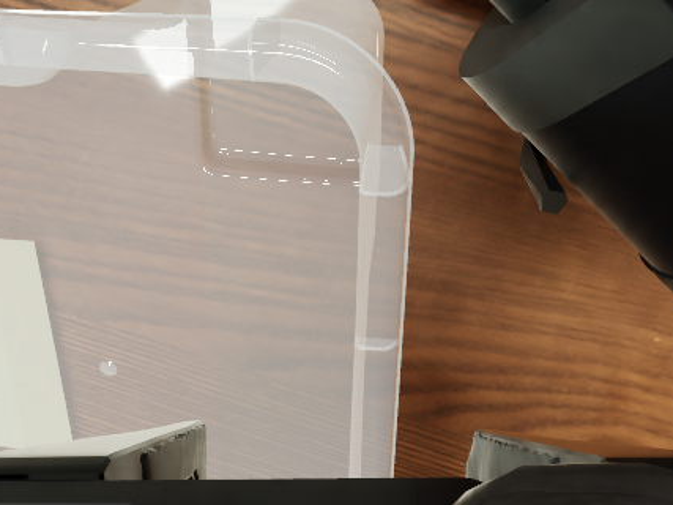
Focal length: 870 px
Query: Find the distance between the point at (535, 258) and the camera. A rough figure will do.
Result: 34 cm
Query: Find the distance between the point at (535, 258) and the point at (528, 5). A rough figure will do.
Result: 21 cm
Query: The point at (550, 314) and the point at (497, 441): distance? A rough figure will do.
Result: 20 cm
Query: In terms of distance to the camera, which is greater: the point at (550, 314) or the point at (560, 453)?
Result: The point at (550, 314)
Query: Which is the far one, the point at (497, 441) or the point at (462, 149)?
Result: The point at (462, 149)
Query: the depth at the point at (438, 59)? A rough figure will do.
Result: 31 cm
